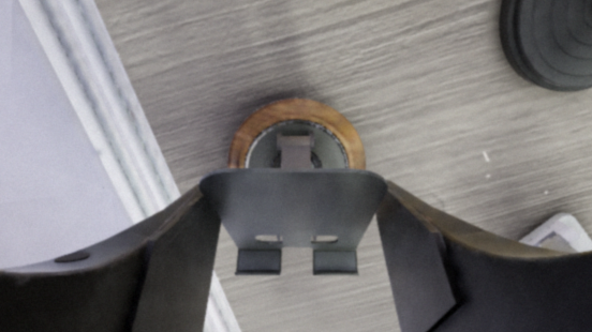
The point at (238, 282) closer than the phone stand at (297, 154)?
No.
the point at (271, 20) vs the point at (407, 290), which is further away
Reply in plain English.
Of the point at (271, 20) and the point at (407, 290), the one with the larger depth is the point at (271, 20).
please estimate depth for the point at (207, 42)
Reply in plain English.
From where the picture was taken, the point at (207, 42) is about 23.3 cm away.
